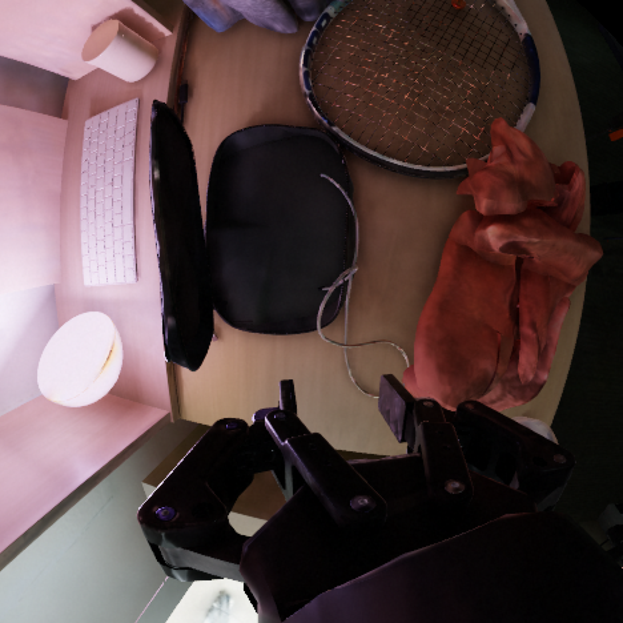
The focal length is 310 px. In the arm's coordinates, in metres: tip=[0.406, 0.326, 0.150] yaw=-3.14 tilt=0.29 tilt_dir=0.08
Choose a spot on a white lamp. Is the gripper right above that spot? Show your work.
White lamp: pixel (92, 361)
Where the gripper would land: (355, 317)
Error right in the picture ≈ -0.317 m
Error up in the picture ≈ -0.040 m
Picture right, in the arm's axes = (cos(yaw), sin(yaw)) = (cos(-3.14), sin(-3.14)) = (-1.000, -0.002)
Picture up, in the arm's axes = (-sin(yaw), cos(yaw)) = (0.002, -1.000)
Move = error right * picture right + error up * picture up = -0.317 * (-1.000, -0.002) + (-0.040) * (0.002, -1.000) = (0.317, 0.041) m
Target = tip + move = (0.406, 0.326) + (0.317, 0.041) = (0.723, 0.367) m
Distance to move = sqrt(0.317^2 + 0.041^2) = 0.320 m
Lined up (within 0.02 m)? 0.320 >= 0.02, so no
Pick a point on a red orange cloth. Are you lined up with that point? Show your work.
Red orange cloth: pixel (470, 314)
Where the gripper would land: (355, 317)
Error right in the picture ≈ 0.109 m
Error up in the picture ≈ 0.023 m
Picture right, in the arm's axes = (cos(yaw), sin(yaw)) = (cos(-3.14), sin(-3.14)) = (-1.000, -0.002)
Picture up, in the arm's axes = (-sin(yaw), cos(yaw)) = (0.002, -1.000)
Move = error right * picture right + error up * picture up = 0.109 * (-1.000, -0.002) + 0.023 * (0.002, -1.000) = (-0.109, -0.023) m
Target = tip + move = (0.406, 0.326) + (-0.109, -0.023) = (0.297, 0.303) m
Distance to move = sqrt((-0.109)^2 + (-0.023)^2) = 0.111 m
Lined up (within 0.02 m)? 0.111 >= 0.02, so no
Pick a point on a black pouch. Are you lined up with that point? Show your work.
Black pouch: pixel (256, 258)
Where the gripper would land: (355, 317)
Error right in the picture ≈ -0.113 m
Error up in the picture ≈ 0.069 m
Picture right, in the arm's axes = (cos(yaw), sin(yaw)) = (cos(-3.14), sin(-3.14)) = (-1.000, -0.002)
Picture up, in the arm's axes = (-sin(yaw), cos(yaw)) = (0.002, -1.000)
Move = error right * picture right + error up * picture up = -0.113 * (-1.000, -0.002) + 0.069 * (0.002, -1.000) = (0.113, -0.069) m
Target = tip + move = (0.406, 0.326) + (0.113, -0.069) = (0.519, 0.257) m
Distance to move = sqrt(0.113^2 + (-0.069)^2) = 0.132 m
Lined up (within 0.02 m)? 0.132 >= 0.02, so no
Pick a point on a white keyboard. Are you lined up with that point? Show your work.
White keyboard: pixel (119, 151)
Where the gripper would land: (355, 317)
Error right in the picture ≈ -0.310 m
Error up in the picture ≈ 0.247 m
Picture right, in the arm's axes = (cos(yaw), sin(yaw)) = (cos(-3.14), sin(-3.14)) = (-1.000, -0.002)
Picture up, in the arm's axes = (-sin(yaw), cos(yaw)) = (0.002, -1.000)
Move = error right * picture right + error up * picture up = -0.310 * (-1.000, -0.002) + 0.247 * (0.002, -1.000) = (0.310, -0.246) m
Target = tip + move = (0.406, 0.326) + (0.310, -0.246) = (0.716, 0.080) m
Distance to move = sqrt(0.310^2 + (-0.246)^2) = 0.396 m
Lined up (within 0.02 m)? 0.396 >= 0.02, so no
